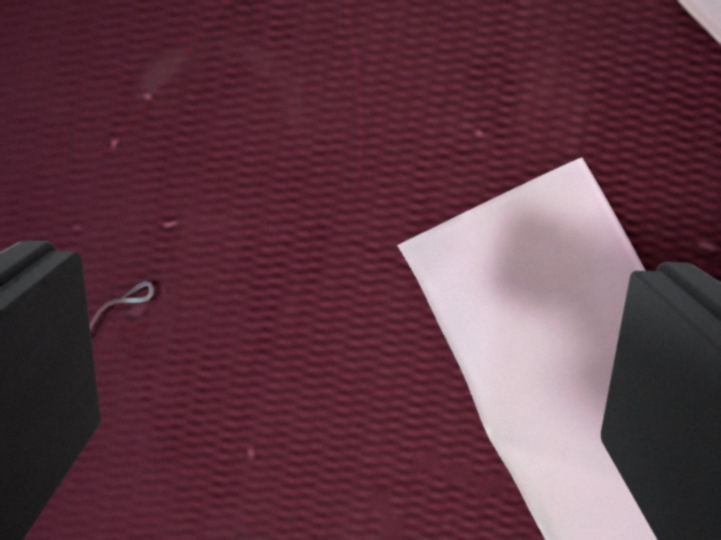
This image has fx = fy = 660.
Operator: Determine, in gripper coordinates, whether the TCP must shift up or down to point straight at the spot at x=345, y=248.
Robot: Down.
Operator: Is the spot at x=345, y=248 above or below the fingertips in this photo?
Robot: Above.
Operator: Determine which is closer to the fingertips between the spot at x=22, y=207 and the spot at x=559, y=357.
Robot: The spot at x=559, y=357.
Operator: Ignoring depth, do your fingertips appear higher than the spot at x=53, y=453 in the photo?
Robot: Yes.
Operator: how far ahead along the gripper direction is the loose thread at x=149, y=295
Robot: 4 inches.
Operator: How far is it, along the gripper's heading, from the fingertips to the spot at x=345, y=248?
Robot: 4 inches.
